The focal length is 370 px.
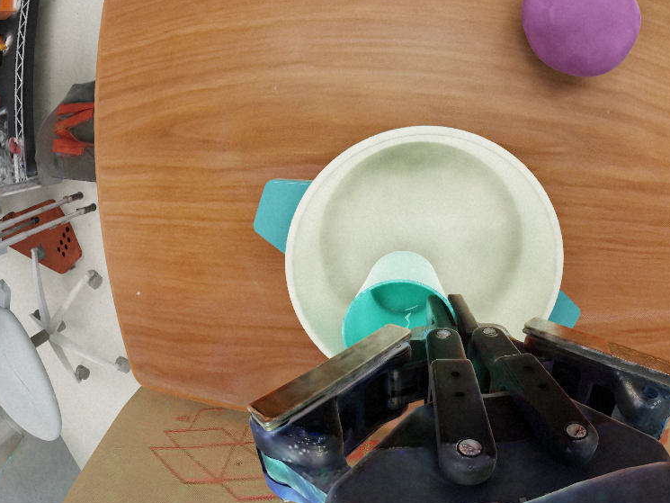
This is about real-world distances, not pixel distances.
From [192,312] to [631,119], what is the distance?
324mm

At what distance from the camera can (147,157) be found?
0.23m

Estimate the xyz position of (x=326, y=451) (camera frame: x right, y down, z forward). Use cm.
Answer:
(-0.3, 4.5, 7.4)

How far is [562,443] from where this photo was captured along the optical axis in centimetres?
5.8

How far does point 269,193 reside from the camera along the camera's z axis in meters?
0.16

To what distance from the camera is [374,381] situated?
0.11m

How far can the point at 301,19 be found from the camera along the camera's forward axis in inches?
7.23

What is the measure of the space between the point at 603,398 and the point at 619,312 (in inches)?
5.80

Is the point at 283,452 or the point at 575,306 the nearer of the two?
the point at 283,452

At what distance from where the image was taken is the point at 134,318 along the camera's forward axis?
0.27 meters

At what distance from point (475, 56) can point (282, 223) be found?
139mm

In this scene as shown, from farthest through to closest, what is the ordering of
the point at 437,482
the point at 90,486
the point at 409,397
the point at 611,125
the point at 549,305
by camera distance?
the point at 90,486 > the point at 611,125 > the point at 549,305 > the point at 409,397 > the point at 437,482

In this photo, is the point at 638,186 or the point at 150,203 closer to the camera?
the point at 638,186

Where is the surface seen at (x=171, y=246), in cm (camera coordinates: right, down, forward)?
(-11.5, -0.4, 24.0)

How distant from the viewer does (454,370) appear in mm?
90

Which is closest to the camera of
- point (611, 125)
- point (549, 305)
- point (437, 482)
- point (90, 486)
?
point (437, 482)

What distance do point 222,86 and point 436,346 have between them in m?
0.19

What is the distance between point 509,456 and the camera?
65mm

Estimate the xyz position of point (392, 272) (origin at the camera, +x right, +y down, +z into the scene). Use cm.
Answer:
(2.4, 0.9, 15.3)

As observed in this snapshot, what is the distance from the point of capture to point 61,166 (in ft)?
2.98

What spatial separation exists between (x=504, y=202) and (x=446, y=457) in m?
0.16

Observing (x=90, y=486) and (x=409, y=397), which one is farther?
(x=90, y=486)

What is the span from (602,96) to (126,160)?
12.42 inches
